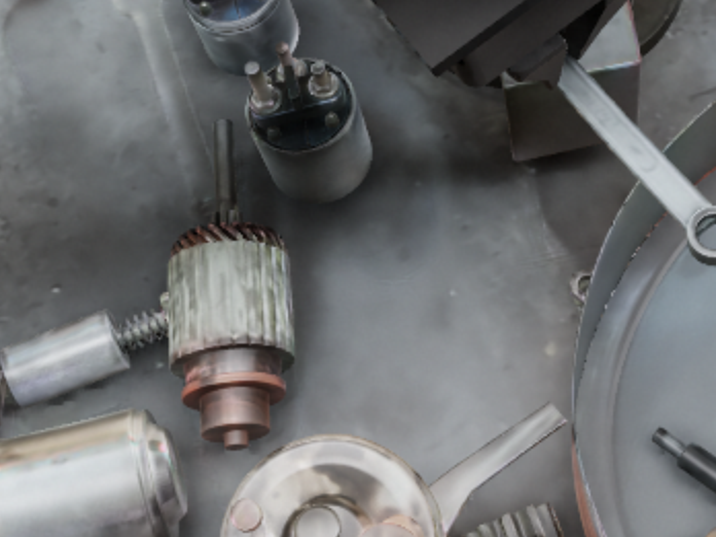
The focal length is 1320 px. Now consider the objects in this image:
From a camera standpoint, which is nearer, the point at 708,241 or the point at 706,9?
the point at 708,241

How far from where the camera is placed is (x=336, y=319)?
0.610m

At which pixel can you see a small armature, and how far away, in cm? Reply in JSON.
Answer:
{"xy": [233, 394], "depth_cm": 56.1}

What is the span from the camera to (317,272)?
621 mm

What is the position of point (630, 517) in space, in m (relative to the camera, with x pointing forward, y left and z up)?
(0.551, -0.114, -0.105)

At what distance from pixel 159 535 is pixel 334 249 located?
0.155m

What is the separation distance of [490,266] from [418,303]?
37 millimetres

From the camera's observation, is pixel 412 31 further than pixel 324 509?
No

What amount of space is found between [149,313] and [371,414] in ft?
0.384

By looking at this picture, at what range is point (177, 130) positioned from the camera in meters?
0.662

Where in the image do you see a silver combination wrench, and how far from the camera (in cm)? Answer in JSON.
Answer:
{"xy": [607, 122], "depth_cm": 46.9}

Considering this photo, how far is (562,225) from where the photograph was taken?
611 millimetres

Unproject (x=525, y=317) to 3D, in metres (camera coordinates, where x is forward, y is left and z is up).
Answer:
(0.596, -0.076, -0.022)

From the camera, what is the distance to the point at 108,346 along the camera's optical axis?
0.594 metres

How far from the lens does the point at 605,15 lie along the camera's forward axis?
1.405 feet

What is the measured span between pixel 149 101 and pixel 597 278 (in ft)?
0.853

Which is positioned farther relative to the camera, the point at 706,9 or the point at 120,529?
the point at 706,9

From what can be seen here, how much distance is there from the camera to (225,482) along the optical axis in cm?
58.9

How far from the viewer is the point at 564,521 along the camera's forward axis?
55.9cm
